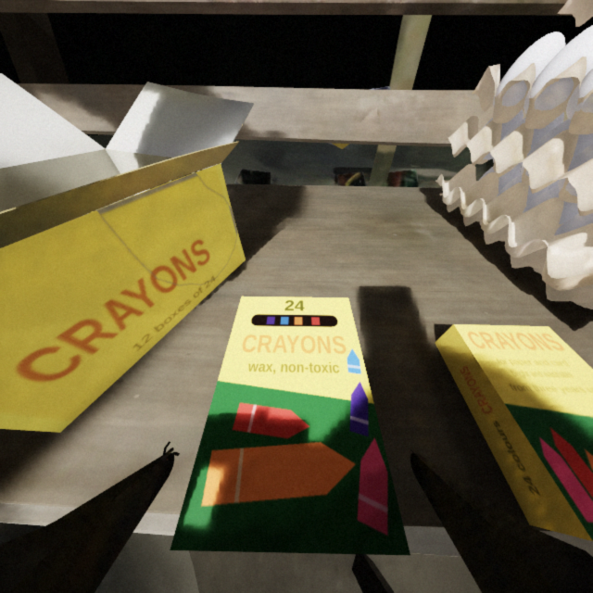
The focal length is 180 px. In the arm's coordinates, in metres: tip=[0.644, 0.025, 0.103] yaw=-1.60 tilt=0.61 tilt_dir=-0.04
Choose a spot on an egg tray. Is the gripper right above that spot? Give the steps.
Egg tray: at (536, 226)
Going straight down, the gripper lands at: (291, 445)
Error right in the image ≈ 0.249 m
Error up in the image ≈ 0.172 m
Image right, in the arm's axes = (cos(yaw), sin(yaw)) = (cos(-1.60), sin(-1.60)) = (-0.029, -1.000)
Image up, in the arm's axes = (-sin(yaw), cos(yaw)) = (1.000, -0.029)
Move = error right * image right + error up * image up = 0.249 * (-0.029, -1.000) + 0.172 * (1.000, -0.029) = (0.165, -0.254) m
Goal = tip + move = (0.644, 0.025) + (0.165, -0.254) = (0.809, -0.229) m
Distance to move = sqrt(0.165^2 + (-0.254)^2) = 0.303 m
Lined up (within 0.02 m)? 0.303 >= 0.02, so no
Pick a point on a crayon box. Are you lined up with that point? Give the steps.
Crayon box: at (296, 372)
Going straight down, the gripper lands at: (291, 445)
Error right in the image ≈ 0.001 m
Error up in the image ≈ 0.026 m
Image right, in the arm's axes = (cos(yaw), sin(yaw)) = (cos(-1.60), sin(-1.60)) = (-0.029, -1.000)
Image up, in the arm's axes = (-sin(yaw), cos(yaw)) = (1.000, -0.029)
Move = error right * image right + error up * image up = 0.001 * (-0.029, -1.000) + 0.026 * (1.000, -0.029) = (0.026, -0.002) m
Goal = tip + move = (0.644, 0.025) + (0.026, -0.002) = (0.670, 0.023) m
Distance to move = sqrt(0.026^2 + (-0.002)^2) = 0.026 m
Lined up (within 0.02 m)? 0.026 >= 0.02, so no
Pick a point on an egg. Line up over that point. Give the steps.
Egg: at (564, 58)
Going straight down, the gripper lands at: (291, 445)
Error right in the image ≈ 0.225 m
Error up in the image ≈ 0.245 m
Image right, in the arm's axes = (cos(yaw), sin(yaw)) = (cos(-1.60), sin(-1.60)) = (-0.029, -1.000)
Image up, in the arm's axes = (-sin(yaw), cos(yaw)) = (1.000, -0.029)
Move = error right * image right + error up * image up = 0.225 * (-0.029, -1.000) + 0.245 * (1.000, -0.029) = (0.238, -0.232) m
Goal = tip + move = (0.644, 0.025) + (0.238, -0.232) = (0.882, -0.207) m
Distance to move = sqrt(0.238^2 + (-0.232)^2) = 0.332 m
Already lined up (within 0.02 m)? 0.332 >= 0.02, so no
